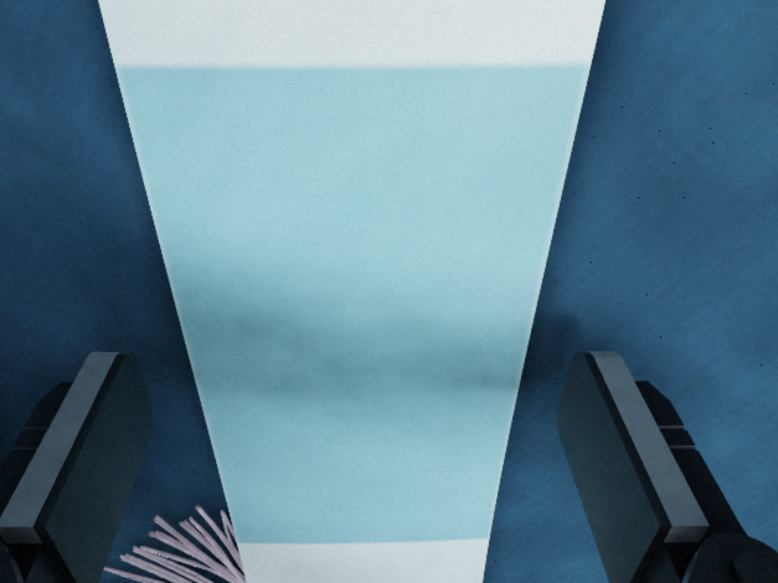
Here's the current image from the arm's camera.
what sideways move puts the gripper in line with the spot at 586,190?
right by 4.0 cm
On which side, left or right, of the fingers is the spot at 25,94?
left
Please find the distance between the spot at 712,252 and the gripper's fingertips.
7.1 cm
